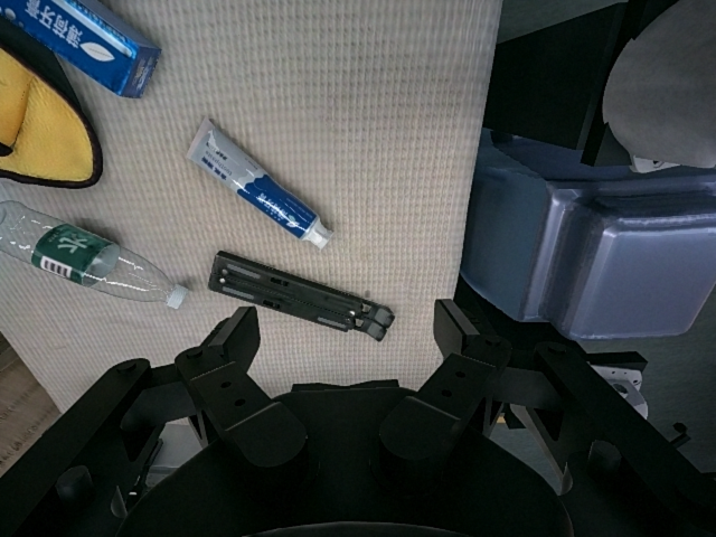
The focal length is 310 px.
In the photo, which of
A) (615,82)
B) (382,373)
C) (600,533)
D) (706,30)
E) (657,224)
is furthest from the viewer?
(382,373)

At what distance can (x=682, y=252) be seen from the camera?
0.42m

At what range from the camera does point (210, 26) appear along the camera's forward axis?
31.2 cm

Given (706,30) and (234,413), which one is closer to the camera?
(234,413)

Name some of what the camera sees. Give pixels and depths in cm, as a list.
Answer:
- black folding stand (229, 283): 44.0 cm
- clear plastic bottle (31, 247): 36.1 cm

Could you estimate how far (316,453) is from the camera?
2.60 inches

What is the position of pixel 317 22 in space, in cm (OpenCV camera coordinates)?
(-4.1, -24.7, 31.2)

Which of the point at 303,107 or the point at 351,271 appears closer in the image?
the point at 303,107

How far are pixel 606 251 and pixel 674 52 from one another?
22.7 centimetres

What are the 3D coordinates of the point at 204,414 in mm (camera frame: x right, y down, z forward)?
(-41, 39, 83)

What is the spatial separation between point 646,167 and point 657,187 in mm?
135

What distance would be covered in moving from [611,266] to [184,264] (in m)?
0.60

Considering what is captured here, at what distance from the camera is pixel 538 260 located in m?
0.51

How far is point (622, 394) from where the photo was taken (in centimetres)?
48.6

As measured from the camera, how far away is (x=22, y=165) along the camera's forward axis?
0.35m

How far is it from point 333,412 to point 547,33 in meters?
0.56

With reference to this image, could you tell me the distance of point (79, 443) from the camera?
0.07m

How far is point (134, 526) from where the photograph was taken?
54mm
